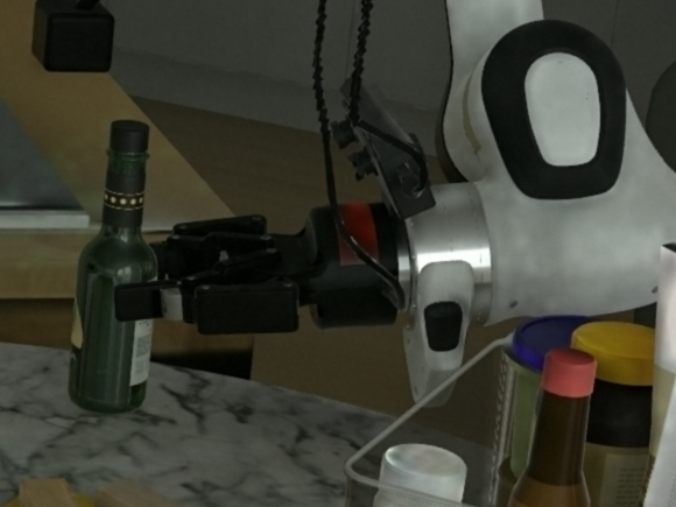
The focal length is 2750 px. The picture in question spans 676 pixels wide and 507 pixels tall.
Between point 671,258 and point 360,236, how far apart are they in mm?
364

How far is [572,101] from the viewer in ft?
5.38

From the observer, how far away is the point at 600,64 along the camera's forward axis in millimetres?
1650

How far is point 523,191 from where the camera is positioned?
164.1 cm

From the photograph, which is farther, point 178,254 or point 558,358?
point 178,254

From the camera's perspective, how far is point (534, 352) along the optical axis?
145.2cm

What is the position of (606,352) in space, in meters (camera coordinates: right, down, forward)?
(0.133, 0.049, 1.365)

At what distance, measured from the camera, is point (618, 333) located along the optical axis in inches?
54.83

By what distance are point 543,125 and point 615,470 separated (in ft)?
1.06

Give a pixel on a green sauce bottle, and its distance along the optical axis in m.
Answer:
(114, 253), 1.618 m

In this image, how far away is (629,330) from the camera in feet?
4.59

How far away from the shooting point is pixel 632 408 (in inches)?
53.69

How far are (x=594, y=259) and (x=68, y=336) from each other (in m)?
0.47

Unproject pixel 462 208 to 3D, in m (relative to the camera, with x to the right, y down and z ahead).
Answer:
(0.074, -0.027, 1.639)

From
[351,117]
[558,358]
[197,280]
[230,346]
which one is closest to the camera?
[558,358]

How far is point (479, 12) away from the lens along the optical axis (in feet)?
5.82

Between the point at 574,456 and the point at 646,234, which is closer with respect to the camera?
the point at 574,456

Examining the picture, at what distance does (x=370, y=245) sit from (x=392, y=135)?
87mm
